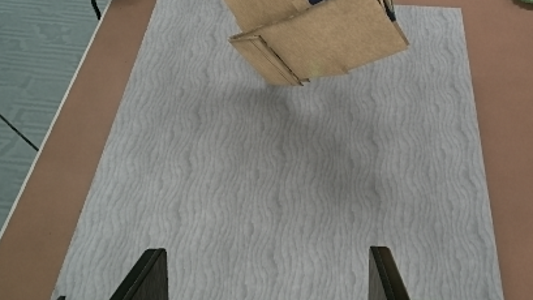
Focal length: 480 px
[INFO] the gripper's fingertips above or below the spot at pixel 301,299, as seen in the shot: Above.
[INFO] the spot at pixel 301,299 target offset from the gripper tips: 9 mm right, then 179 mm down, then 284 mm forward.
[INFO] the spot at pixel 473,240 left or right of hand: Right.
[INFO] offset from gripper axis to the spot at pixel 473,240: 188 mm right, then 136 mm down.
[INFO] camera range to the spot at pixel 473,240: 499 mm.
